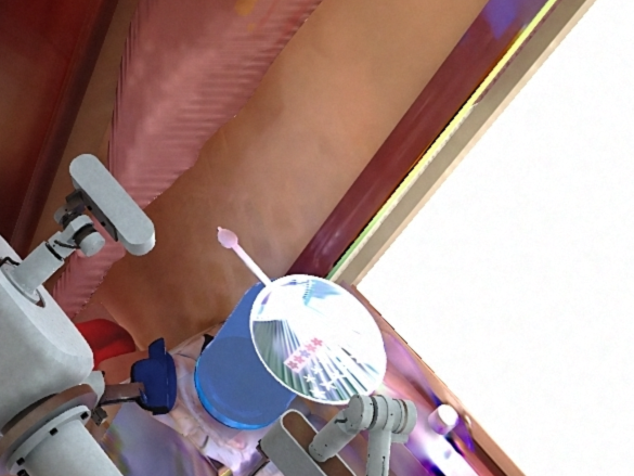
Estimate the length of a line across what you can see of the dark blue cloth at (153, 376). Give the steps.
True size ≈ 15.2 cm
Edge pixels: (153, 341), (153, 415)
Size in the image = 415 − 341 = 74 px
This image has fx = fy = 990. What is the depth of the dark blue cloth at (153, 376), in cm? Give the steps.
Distance from the camera = focal length × true size / size in the image = 990 × 15.2 / 74 = 203.4 cm
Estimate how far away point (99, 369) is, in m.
2.30
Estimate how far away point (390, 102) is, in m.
1.64
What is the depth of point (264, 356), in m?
1.74
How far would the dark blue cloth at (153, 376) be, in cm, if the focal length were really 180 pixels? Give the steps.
Distance from the camera = focal length × true size / size in the image = 180 × 15.2 / 74 = 37.0 cm
